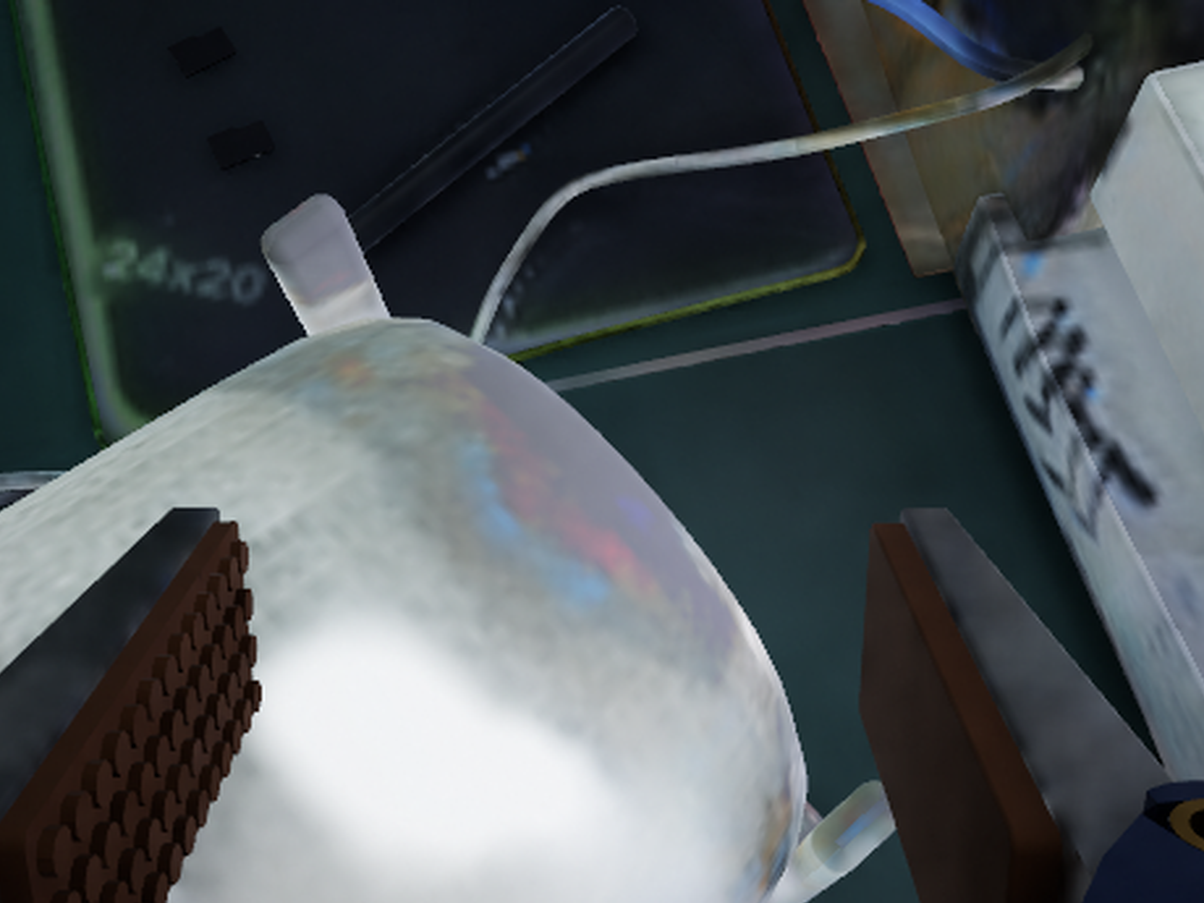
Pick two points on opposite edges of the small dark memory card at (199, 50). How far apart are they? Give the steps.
True span ~ 1.5 cm
Opposite edges: (176, 62), (227, 37)
Apparent span = sqrt((227 - 176)**2 + (62 - 37)**2) = 57 px
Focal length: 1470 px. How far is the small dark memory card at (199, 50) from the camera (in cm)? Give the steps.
Distance = focal length * true span / apparent span = 1470 * 1.5 / 57 = 38.7 cm
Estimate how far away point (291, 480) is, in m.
0.163
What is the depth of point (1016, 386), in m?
0.344
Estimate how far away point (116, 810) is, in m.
0.103
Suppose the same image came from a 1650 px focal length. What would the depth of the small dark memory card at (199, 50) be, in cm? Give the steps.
Distance = focal length * true span / apparent span = 1650 * 1.5 / 57 = 43.4 cm
